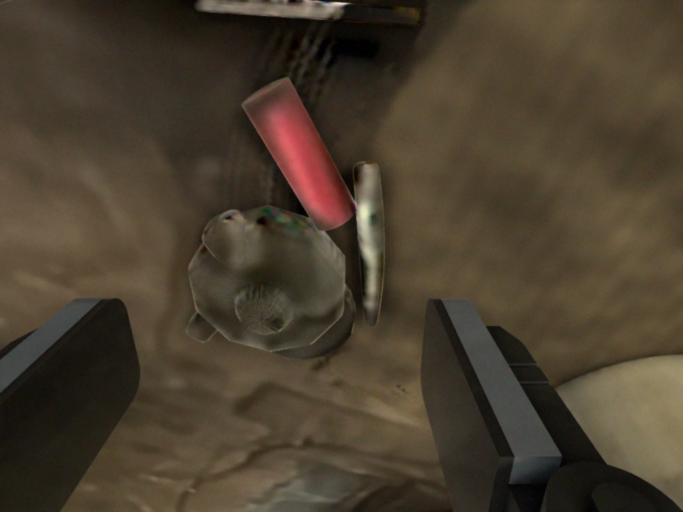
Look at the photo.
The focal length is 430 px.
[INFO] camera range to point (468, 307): 7.2 centimeters
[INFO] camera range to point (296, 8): 6.8 centimeters
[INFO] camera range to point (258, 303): 8.2 centimeters
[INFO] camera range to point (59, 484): 6.2 centimeters
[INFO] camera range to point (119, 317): 7.8 centimeters
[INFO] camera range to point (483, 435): 4.9 centimeters
